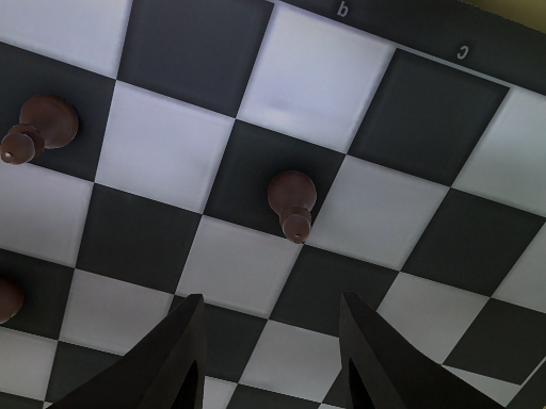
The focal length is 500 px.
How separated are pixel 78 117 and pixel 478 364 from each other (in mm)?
175

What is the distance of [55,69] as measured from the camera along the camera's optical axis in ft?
0.478

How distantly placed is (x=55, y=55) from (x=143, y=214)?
0.056 meters

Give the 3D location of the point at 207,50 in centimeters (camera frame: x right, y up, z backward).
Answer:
(-1.9, 4.4, -14.3)

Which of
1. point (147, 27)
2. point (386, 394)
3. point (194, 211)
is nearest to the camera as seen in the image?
point (386, 394)

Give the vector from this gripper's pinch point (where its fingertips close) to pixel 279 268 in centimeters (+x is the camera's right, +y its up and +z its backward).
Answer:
(0.3, 0.2, -6.3)

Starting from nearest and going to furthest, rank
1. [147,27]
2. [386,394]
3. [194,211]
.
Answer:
[386,394], [147,27], [194,211]

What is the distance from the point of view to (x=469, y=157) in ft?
0.521

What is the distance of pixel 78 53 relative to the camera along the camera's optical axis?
144 mm

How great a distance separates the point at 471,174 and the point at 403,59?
0.148 feet

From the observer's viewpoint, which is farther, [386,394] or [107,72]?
[107,72]

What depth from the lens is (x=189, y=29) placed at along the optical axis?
140mm

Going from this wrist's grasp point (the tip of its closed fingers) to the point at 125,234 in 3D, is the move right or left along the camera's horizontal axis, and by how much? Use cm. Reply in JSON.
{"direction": "left", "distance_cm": 5.1}

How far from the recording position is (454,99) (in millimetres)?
150

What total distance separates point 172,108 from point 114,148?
0.92 inches

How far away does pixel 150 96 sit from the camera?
14.9 cm

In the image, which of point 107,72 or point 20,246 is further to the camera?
point 20,246

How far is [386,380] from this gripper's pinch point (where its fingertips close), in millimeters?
47

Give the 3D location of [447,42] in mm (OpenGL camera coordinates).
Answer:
(49, 46, -142)

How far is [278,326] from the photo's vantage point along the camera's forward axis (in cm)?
19.2

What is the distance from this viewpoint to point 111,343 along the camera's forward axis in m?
0.197

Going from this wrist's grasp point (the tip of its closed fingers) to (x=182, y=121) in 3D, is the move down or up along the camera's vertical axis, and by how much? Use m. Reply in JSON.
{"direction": "up", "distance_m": 0.050}

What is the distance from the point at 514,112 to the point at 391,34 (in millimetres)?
46

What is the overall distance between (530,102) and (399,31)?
46 mm

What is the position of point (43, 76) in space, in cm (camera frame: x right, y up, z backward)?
(-6.7, 3.7, -14.7)

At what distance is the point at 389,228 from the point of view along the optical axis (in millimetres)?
171

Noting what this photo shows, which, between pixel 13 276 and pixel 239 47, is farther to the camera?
pixel 13 276
